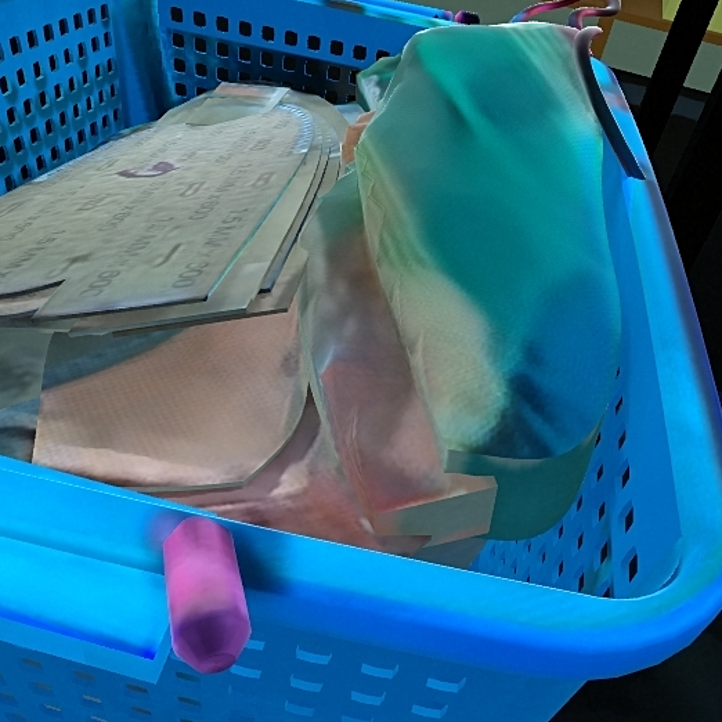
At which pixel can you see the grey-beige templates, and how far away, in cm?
(179, 209), 29.5 cm

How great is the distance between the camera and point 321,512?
20.0 cm

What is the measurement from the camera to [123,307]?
222 millimetres

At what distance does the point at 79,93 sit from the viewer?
1.413 ft

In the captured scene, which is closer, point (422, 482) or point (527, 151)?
point (422, 482)

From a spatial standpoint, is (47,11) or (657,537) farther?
(47,11)

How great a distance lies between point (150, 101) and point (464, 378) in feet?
1.270

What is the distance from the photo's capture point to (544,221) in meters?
0.238

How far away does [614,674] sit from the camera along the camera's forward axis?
121 millimetres

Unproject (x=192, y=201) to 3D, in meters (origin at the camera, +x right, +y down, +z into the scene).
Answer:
(-0.069, -0.066, 0.302)

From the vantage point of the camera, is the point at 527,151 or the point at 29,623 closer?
the point at 29,623

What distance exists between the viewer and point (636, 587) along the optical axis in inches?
6.14

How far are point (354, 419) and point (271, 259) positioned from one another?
6.8 centimetres

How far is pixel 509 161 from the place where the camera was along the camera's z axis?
0.259 m

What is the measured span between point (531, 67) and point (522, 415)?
18.0 centimetres

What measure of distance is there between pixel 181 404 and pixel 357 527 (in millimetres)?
75

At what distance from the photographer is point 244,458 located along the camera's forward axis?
0.702 feet

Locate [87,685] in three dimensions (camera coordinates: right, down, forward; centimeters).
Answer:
(-7.3, 8.7, 19.2)
